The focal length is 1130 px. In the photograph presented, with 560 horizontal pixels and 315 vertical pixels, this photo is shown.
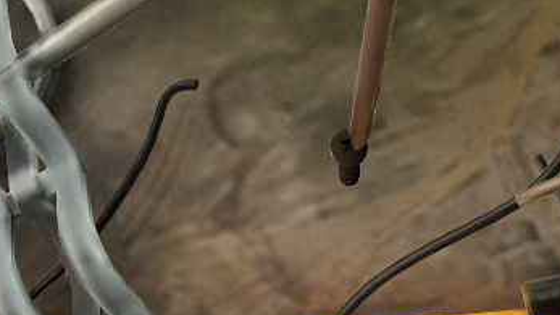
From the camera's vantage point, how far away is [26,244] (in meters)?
0.207

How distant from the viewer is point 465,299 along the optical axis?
0.182m

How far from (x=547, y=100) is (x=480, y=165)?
0.014 m

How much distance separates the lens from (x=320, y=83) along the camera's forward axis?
0.186 meters

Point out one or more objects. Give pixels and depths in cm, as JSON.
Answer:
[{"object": "green screwdriver", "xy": [375, 46], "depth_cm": 12.9}]

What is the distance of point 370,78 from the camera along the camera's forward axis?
5.28 inches

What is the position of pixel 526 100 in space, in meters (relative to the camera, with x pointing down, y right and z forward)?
(-0.009, 0.038, 0.175)

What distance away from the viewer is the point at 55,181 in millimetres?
174

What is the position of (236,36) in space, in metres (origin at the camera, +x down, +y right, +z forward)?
(-0.020, -0.007, 0.190)

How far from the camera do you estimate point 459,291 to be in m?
0.182

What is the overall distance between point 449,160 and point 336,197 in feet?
0.065

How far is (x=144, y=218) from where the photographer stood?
0.199 m

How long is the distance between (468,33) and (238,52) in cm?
3.8

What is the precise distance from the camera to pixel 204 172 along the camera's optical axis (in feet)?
0.637
